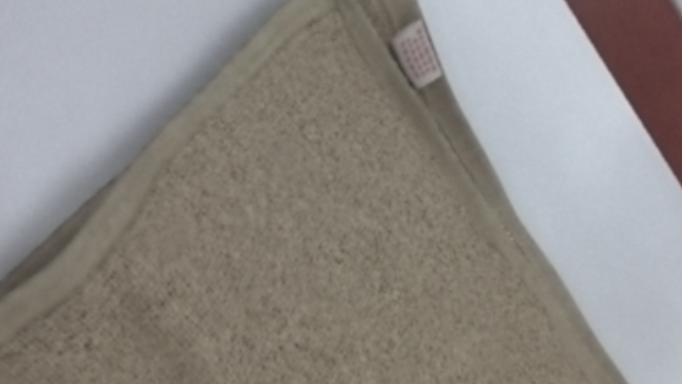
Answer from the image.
(1) please estimate depth for the spot at pixel x=464, y=233
Measure in centimeters. A rough figure will do.
Solution: ~51 cm
(2) Please compare the spot at pixel x=363, y=115 and the spot at pixel x=118, y=0 and say which is nearer to the camera.
Solution: The spot at pixel x=118, y=0
(3) distance camera the spot at pixel x=224, y=379
Measure in centimeters. A rough figure will do.
Solution: ~36 cm
(4) Camera-to-spot at pixel x=501, y=124 range in centimeters? A rough figure will do.
Solution: ~58 cm
(5) Could you work out the distance between the spot at pixel x=363, y=115 and the spot at pixel x=474, y=229 in centimeters? A rough figure will do.
Solution: ~8 cm
(6) Of the spot at pixel x=474, y=229 and the spot at pixel x=115, y=36, which lies nearer to the camera?
Solution: The spot at pixel x=115, y=36
